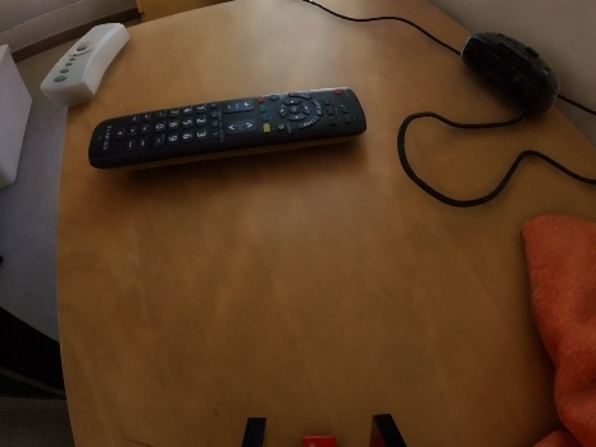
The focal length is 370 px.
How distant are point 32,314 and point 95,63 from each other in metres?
1.006

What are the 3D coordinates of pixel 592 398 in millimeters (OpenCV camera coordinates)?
(145, 93, 131)

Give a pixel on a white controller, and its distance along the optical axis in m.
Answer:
(99, 42), 0.327 m

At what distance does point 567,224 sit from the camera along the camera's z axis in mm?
217

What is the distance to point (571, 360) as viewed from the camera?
5.96 inches

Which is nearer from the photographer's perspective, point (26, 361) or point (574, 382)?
point (574, 382)

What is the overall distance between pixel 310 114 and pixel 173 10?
1.597 meters

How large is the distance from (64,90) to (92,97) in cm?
3.2

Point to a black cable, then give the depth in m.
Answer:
(404, 162), 0.232 m

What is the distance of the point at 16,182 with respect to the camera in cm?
123.5

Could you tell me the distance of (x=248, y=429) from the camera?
121 millimetres

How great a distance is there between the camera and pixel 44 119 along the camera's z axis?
4.721ft

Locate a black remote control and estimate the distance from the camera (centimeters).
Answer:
(287, 126), 25.9 centimeters

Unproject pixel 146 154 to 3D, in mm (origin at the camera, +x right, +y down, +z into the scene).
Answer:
(-107, -47, 244)

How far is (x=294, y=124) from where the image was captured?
26.0cm

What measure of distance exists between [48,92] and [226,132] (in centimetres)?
21.3

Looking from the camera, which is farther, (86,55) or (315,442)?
(86,55)

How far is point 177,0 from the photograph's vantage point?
4.654ft

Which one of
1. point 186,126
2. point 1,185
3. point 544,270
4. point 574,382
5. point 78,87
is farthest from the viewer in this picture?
point 1,185

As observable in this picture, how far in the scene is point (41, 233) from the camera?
111.0 centimetres
